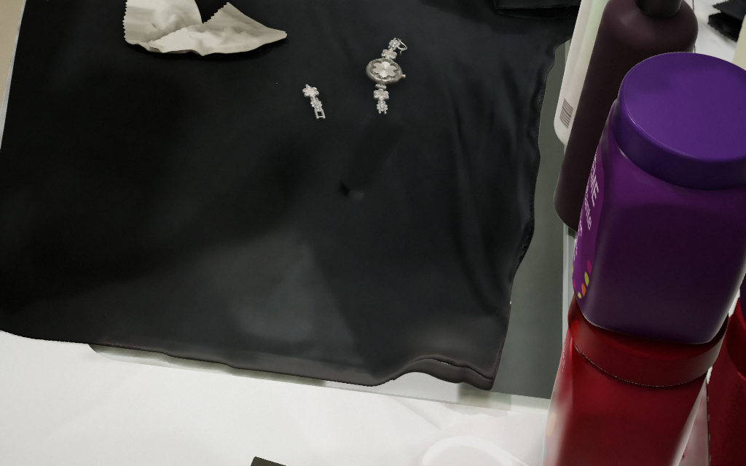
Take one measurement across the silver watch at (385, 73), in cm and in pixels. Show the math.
Actual span ~ 2.8 cm
Opposite edges: (367, 64), (398, 81)
Apparent span = sqrt((398 - 367)**2 + (81 - 64)**2) = 35 px
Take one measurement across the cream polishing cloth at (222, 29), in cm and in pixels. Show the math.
Actual span ~ 13.0 cm
Opposite edges: (123, 23), (286, 33)
Apparent span = sqrt((286 - 123)**2 + (33 - 23)**2) = 163 px
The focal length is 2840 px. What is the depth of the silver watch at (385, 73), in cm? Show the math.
Distance = focal length * actual span / apparent span = 2840 * 2.8 / 35 = 227.2 cm
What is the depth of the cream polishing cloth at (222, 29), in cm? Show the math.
Distance = focal length * actual span / apparent span = 2840 * 13.0 / 163 = 226.5 cm
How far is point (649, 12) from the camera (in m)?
2.016
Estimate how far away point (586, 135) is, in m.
2.091
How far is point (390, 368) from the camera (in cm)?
201.3
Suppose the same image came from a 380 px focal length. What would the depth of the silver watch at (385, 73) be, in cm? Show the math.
Distance = focal length * actual span / apparent span = 380 * 2.8 / 35 = 30.4 cm
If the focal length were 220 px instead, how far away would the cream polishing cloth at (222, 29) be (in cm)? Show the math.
Distance = focal length * actual span / apparent span = 220 * 13.0 / 163 = 17.5 cm
